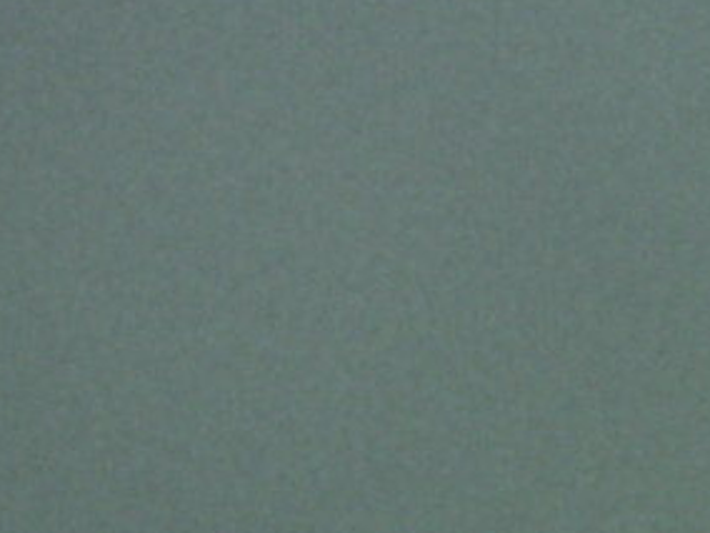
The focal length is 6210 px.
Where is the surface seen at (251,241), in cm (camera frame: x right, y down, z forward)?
(-1.0, -0.2, 58.3)

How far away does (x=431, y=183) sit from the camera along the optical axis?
55.8cm

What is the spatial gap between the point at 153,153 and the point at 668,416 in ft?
0.176

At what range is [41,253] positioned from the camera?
60.5cm

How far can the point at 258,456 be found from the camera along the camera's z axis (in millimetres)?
618

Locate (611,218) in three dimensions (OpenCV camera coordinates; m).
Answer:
(0.023, -0.004, 0.548)

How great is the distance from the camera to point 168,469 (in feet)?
2.068

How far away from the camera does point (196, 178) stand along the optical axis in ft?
1.896

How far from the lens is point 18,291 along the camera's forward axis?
614mm

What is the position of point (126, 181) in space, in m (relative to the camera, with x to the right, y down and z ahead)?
(-0.022, -0.008, 0.585)

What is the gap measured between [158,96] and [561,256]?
4.1 cm

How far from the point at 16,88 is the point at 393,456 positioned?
0.055 meters

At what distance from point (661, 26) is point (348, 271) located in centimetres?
6.9

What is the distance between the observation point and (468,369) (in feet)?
1.912

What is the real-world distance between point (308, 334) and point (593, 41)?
76 millimetres

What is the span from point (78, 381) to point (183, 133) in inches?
2.30

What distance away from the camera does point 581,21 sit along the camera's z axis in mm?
523

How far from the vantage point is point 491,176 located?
0.552 metres
